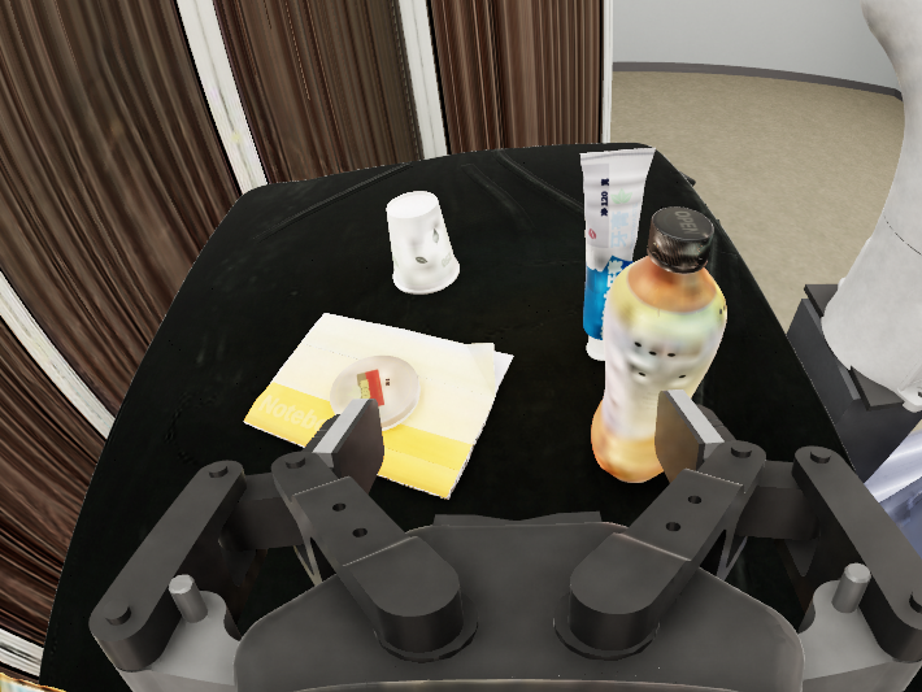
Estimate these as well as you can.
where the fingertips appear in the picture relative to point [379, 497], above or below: Above.
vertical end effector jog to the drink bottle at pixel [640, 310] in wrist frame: Up: 1.3 cm.
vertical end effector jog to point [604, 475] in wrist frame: Down: 13.3 cm.
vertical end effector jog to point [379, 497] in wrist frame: Down: 15.1 cm.
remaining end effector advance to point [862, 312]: 24.2 cm.
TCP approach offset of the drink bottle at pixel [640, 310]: 9.3 cm.
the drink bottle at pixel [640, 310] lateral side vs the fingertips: Right.
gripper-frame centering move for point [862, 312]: Right: 32.6 cm, then down: 1.5 cm.
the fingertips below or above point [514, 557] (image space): Above.
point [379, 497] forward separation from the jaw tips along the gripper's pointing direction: 16.8 cm.
